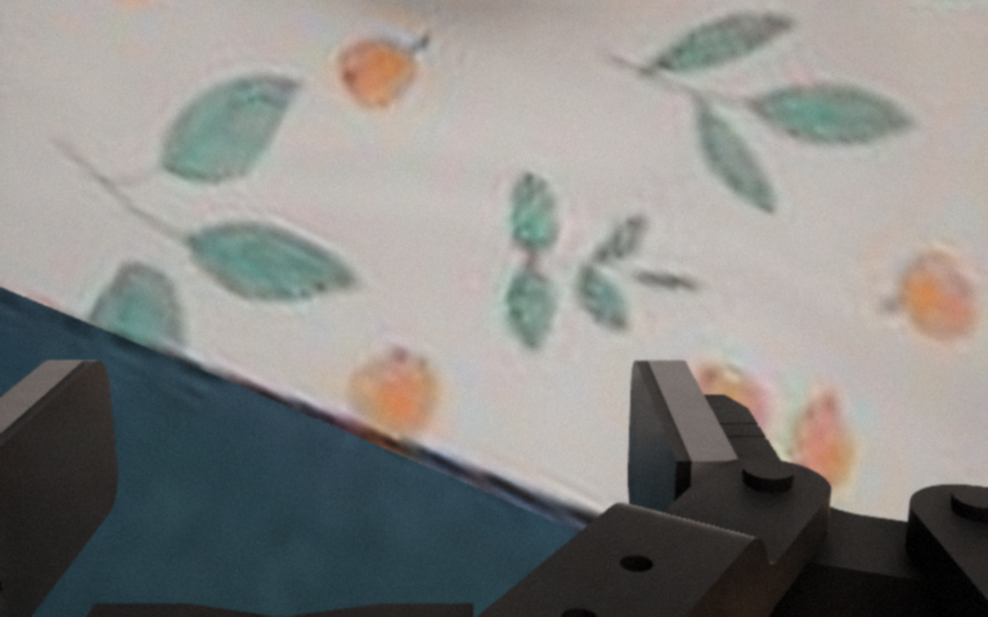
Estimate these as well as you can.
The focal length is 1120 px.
Getting the TCP in line with point [359, 468] takes 2 cm to the left and 7 cm down.
The forward distance from the fingertips along the gripper's axis to point [917, 82] is 19 cm.
For the fingertips to be even with point [652, 232], the arm must advance 16 cm.
